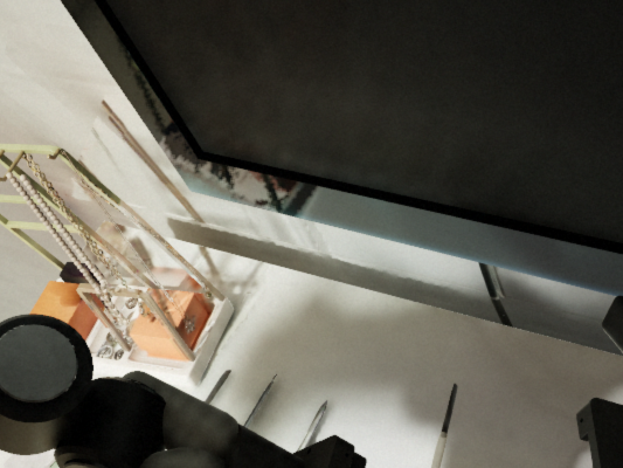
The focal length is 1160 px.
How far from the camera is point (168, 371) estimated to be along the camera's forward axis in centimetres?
100.8

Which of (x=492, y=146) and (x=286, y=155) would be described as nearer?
(x=492, y=146)

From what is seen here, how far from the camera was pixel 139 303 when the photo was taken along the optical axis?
985mm

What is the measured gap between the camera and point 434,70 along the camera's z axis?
70.2 centimetres

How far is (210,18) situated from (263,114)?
96 millimetres

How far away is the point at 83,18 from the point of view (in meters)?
0.856

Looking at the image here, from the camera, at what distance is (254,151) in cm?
90.8

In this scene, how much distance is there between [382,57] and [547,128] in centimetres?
11.1

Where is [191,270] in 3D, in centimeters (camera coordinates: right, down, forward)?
(-10.3, 3.1, 99.0)

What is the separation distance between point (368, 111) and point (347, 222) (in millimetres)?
150

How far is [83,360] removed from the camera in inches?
25.10

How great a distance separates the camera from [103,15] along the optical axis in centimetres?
83.8

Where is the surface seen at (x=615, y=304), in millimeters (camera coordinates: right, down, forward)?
(172, 40, 653)

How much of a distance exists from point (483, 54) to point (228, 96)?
0.251m

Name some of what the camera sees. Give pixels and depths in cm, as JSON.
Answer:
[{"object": "translucent handled screwdriver", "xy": [438, 462], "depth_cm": 74.9}, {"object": "white jewelry tray", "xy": [129, 362], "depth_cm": 103.6}]

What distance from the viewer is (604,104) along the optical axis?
2.118ft

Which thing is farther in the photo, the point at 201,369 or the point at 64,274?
the point at 64,274

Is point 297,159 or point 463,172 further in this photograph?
point 297,159
